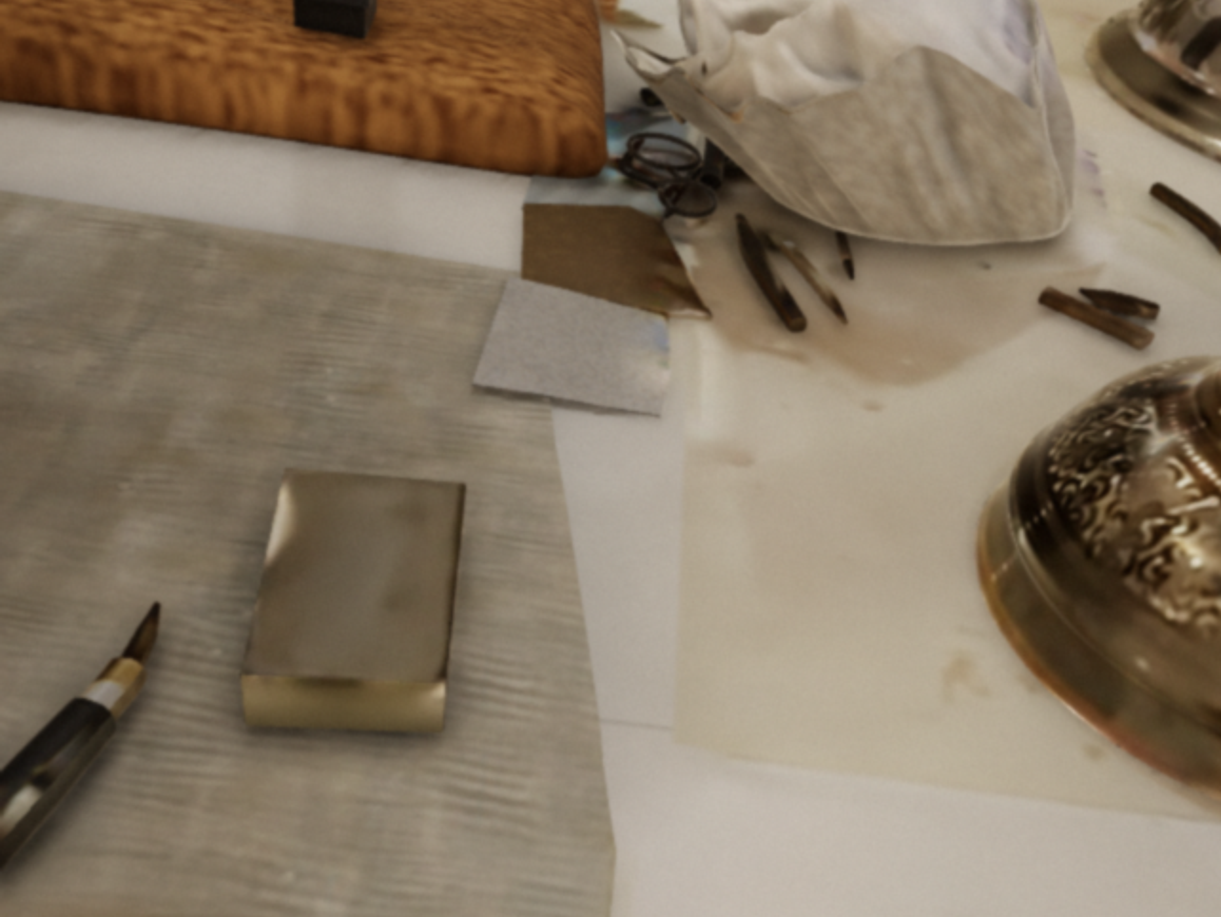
Prompt: the grey brown rectangular block located at column 312, row 657 how wide
Report lengths in inches.
Response: 2.5 inches

Prompt: Give the depth of the white bag located at column 917, row 96 relative to the camera. Report lengths in inches.
Response: 27.8 inches

Prompt: Please estimate how far the white bag located at column 917, row 96 lies from the flat grey square located at column 609, row 347. Report lengths in inches.
Response: 7.9 inches

Prompt: Which is closest to the camera between the flat grey square located at column 609, row 347 and the eyeglasses located at column 681, row 202?
Response: The flat grey square

